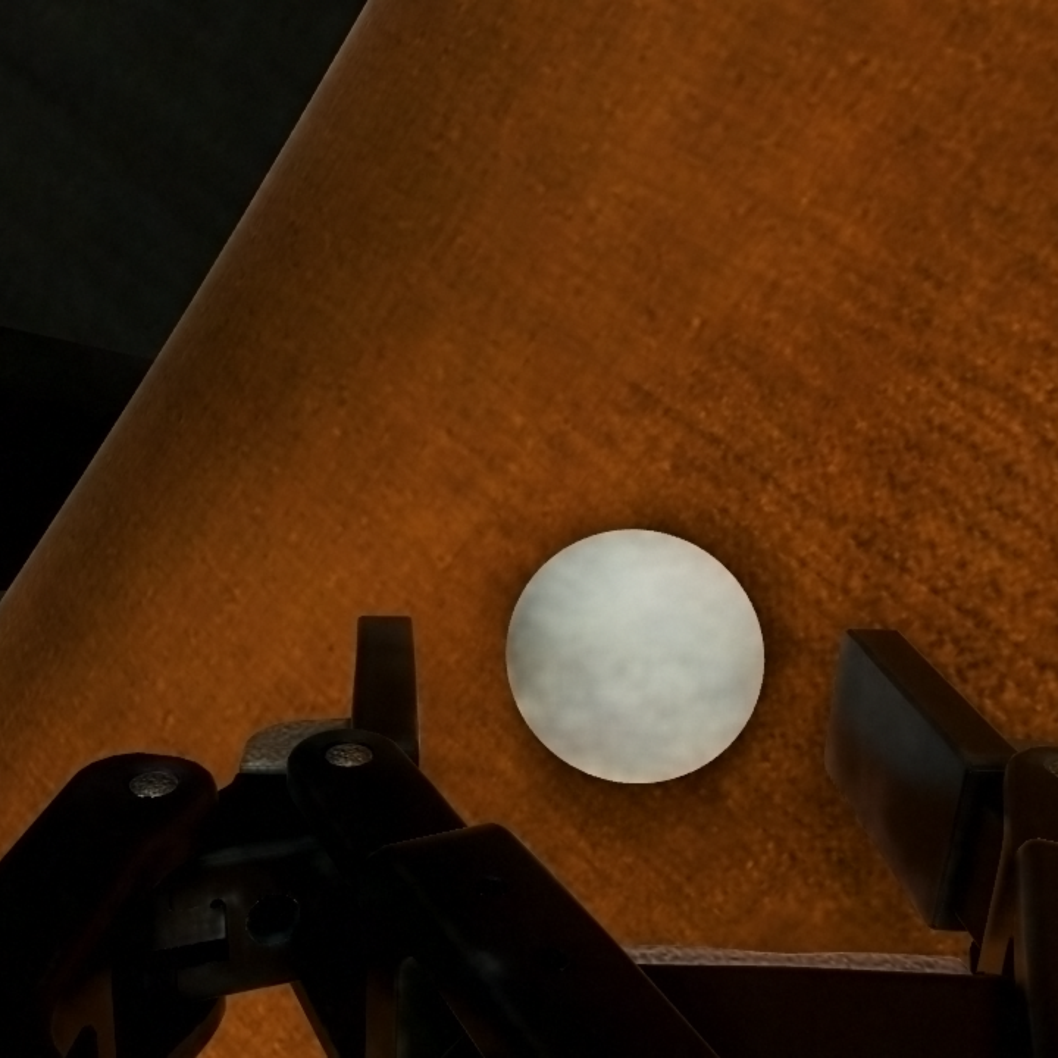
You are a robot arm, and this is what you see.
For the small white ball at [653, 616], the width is 4 cm.
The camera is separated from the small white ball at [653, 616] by 16 cm.
